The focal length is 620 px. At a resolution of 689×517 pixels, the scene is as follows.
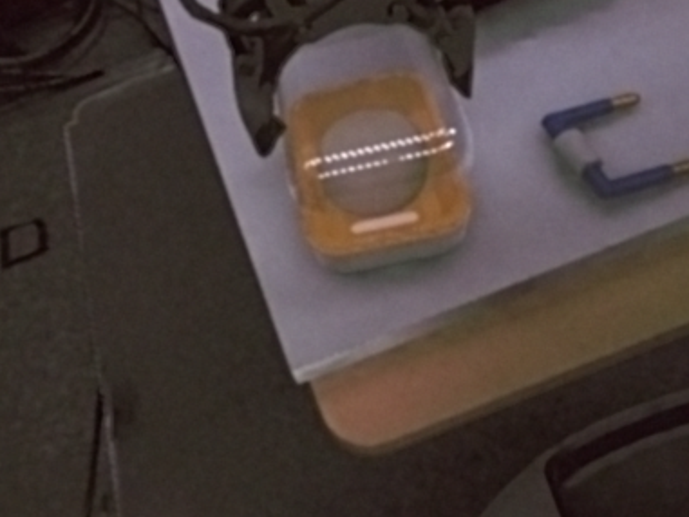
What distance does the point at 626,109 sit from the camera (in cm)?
40.8

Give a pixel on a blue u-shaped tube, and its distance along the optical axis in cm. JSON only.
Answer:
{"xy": [572, 141], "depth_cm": 37.6}

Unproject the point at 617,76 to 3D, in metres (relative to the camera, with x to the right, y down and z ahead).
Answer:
(0.176, -0.120, 0.424)

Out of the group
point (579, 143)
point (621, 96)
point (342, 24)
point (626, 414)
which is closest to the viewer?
point (342, 24)

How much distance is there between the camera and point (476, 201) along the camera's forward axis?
0.385m

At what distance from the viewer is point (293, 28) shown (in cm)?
21.6

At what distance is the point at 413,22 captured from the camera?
0.274 metres

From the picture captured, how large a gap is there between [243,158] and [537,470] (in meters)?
0.436

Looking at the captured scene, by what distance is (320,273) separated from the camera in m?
0.371

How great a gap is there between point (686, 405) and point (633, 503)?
11.6 centimetres

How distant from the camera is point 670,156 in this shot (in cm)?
38.5

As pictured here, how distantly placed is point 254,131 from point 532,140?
191 millimetres

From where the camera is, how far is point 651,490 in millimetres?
692

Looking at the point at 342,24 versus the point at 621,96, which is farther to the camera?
the point at 621,96

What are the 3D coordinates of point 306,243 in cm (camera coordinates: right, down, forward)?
(-2.5, -1.0, 38.5)

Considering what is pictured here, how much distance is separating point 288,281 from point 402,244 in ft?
0.239

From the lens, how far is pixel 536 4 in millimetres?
475
